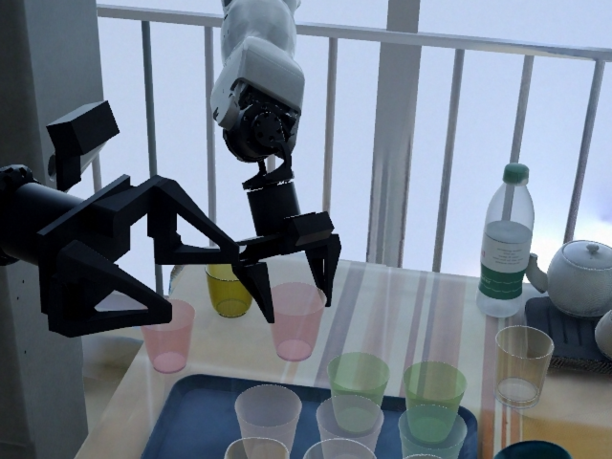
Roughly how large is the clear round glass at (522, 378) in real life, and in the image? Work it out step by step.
Actual size: about 10.2 cm
Edge pixels: (521, 409), (525, 326)
Size in pixels = sqrt((525 - 521)^2 + (409 - 326)^2) = 83 px
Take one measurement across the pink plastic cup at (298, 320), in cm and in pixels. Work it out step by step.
Actual size: about 9.5 cm
Edge pixels: (297, 361), (299, 282)
Size in pixels = sqrt((299 - 297)^2 + (361 - 282)^2) = 79 px
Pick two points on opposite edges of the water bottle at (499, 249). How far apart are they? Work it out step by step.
Actual size: about 6.5 cm
Edge pixels: (481, 247), (529, 253)
Size in pixels = sqrt((529 - 481)^2 + (253 - 247)^2) = 48 px
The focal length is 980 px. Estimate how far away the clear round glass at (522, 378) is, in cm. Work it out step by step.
Distance from the camera = focal length * actual size / size in pixels = 980 * 10.2 / 83 = 120.4 cm
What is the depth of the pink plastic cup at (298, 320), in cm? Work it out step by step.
Distance from the camera = focal length * actual size / size in pixels = 980 * 9.5 / 79 = 117.8 cm
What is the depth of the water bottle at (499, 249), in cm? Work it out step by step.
Distance from the camera = focal length * actual size / size in pixels = 980 * 6.5 / 48 = 132.7 cm
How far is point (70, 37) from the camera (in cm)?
105.2
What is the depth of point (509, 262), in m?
1.330
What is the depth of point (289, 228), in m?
1.072
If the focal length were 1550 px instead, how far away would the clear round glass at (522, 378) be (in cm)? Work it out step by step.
Distance from the camera = focal length * actual size / size in pixels = 1550 * 10.2 / 83 = 190.5 cm
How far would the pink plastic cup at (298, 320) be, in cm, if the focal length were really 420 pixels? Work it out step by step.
Distance from the camera = focal length * actual size / size in pixels = 420 * 9.5 / 79 = 50.5 cm
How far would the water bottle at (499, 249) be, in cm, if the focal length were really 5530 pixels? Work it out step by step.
Distance from the camera = focal length * actual size / size in pixels = 5530 * 6.5 / 48 = 748.9 cm
